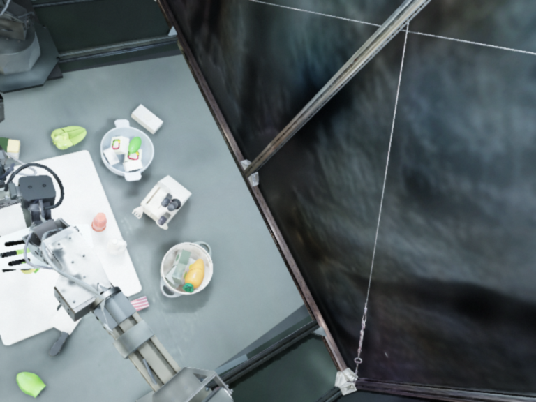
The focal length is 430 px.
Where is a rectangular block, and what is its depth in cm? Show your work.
Position in the image: (142, 114)
Opposite edges: (135, 110), (158, 128)
Apparent size = sqrt((158 - 135)^2 + (128 - 110)^2) = 29 px
Actual size: about 7.1 cm
Depth = focal length * actual size / apparent size = 430 * 7.1 / 29 = 105.3 cm
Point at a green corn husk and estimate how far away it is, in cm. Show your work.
Position in the image: (28, 380)
Opposite edges: (18, 373), (39, 392)
Apparent size = sqrt((39 - 18)^2 + (392 - 373)^2) = 28 px
Actual size: about 5.5 cm
Depth = focal length * actual size / apparent size = 430 * 5.5 / 28 = 84.5 cm
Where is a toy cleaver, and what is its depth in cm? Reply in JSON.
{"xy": [58, 320], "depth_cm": 89.3}
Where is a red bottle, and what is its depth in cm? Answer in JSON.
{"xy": [100, 221], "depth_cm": 91.6}
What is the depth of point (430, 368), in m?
0.858
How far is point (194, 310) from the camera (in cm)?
101.7
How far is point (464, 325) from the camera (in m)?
0.749
